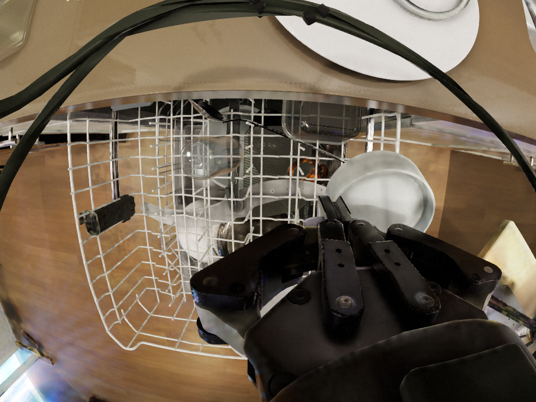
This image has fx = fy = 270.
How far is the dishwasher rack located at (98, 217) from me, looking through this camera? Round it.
41 centimetres

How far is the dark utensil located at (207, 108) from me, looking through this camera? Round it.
46 centimetres

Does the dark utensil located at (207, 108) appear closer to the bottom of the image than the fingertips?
no

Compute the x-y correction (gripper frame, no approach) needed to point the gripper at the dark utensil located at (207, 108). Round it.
16 centimetres left; 5 centimetres up

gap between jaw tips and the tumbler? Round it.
25 centimetres

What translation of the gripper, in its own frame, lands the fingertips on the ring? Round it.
8 centimetres right; 15 centimetres up; 5 centimetres forward

